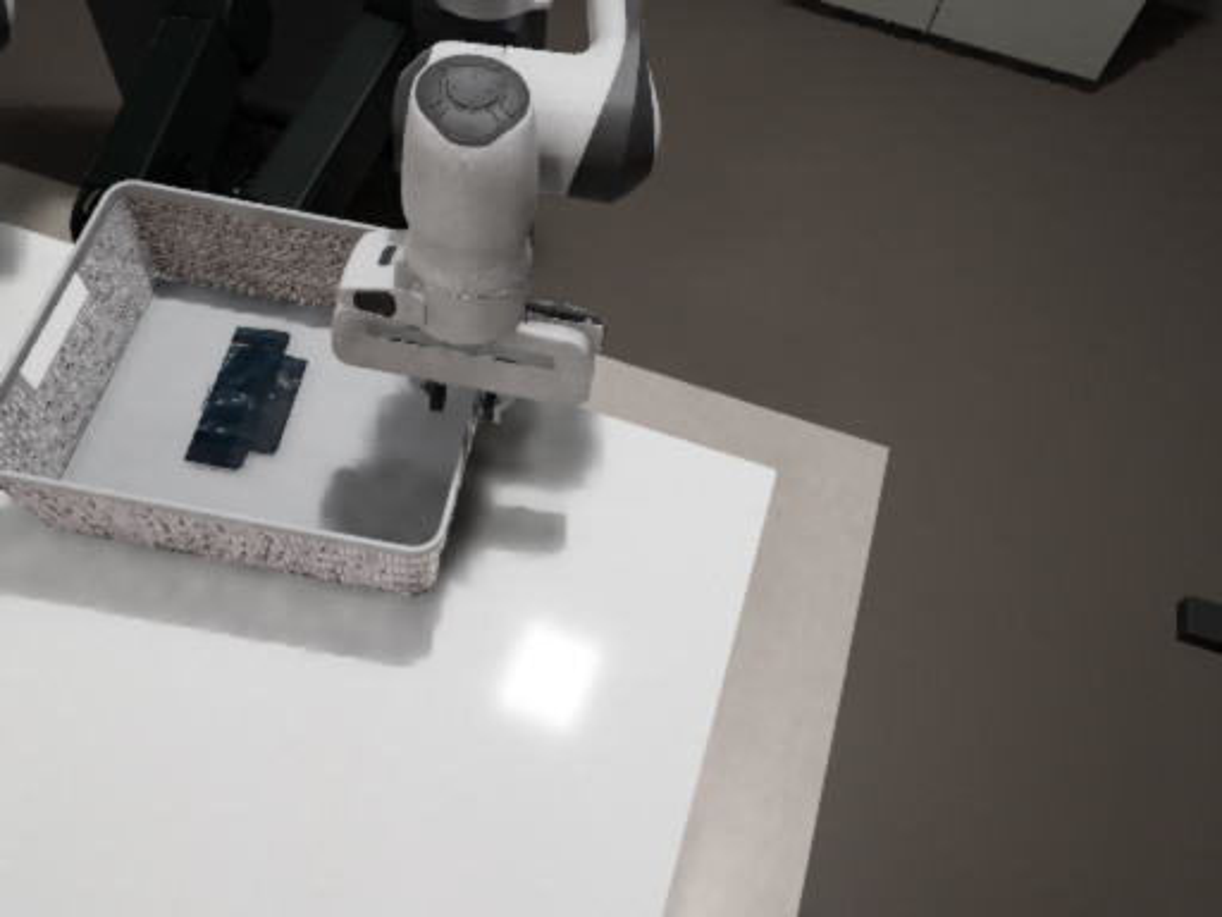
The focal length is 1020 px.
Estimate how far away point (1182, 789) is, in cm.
156.0
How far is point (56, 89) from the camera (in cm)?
203.2
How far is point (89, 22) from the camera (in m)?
2.138
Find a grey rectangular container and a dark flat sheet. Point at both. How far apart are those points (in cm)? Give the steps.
Grey rectangular container: at (368, 490), depth ≈ 91.6 cm
Dark flat sheet: at (247, 392), depth ≈ 94.6 cm
Gap across the image ≈ 15.0 cm
Depth gap = 94.6 − 91.6 = 3.0 cm
Straight-line distance = √(gap across the image² + depth gap²) = √(15.0² + 3.0²) = 15.3 cm
